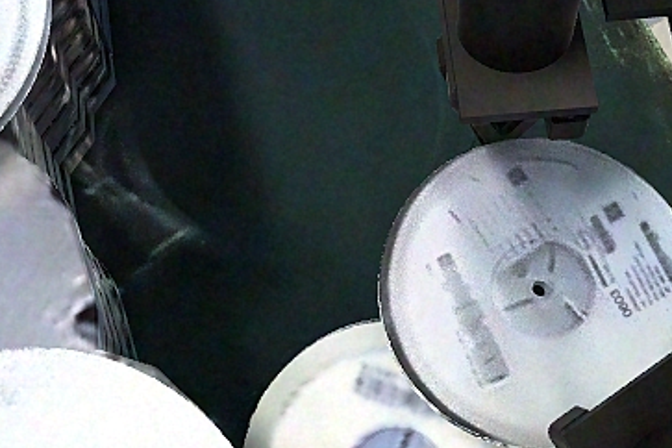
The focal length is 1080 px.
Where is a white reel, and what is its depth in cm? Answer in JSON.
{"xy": [598, 345], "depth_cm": 58.7}
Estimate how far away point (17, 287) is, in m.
0.47
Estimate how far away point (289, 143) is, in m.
0.67
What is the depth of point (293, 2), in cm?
68.5
